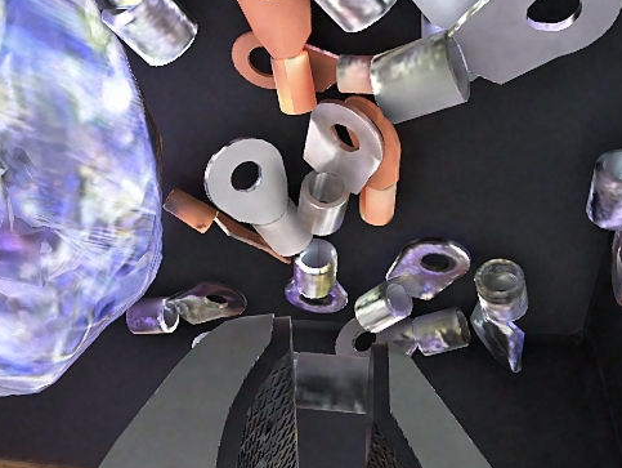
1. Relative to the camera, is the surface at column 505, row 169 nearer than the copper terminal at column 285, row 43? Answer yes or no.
no
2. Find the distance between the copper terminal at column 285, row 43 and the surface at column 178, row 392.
The distance is about 86 mm.
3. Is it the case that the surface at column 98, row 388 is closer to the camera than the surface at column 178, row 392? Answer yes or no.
no
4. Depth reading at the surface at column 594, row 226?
Approximately 193 mm.
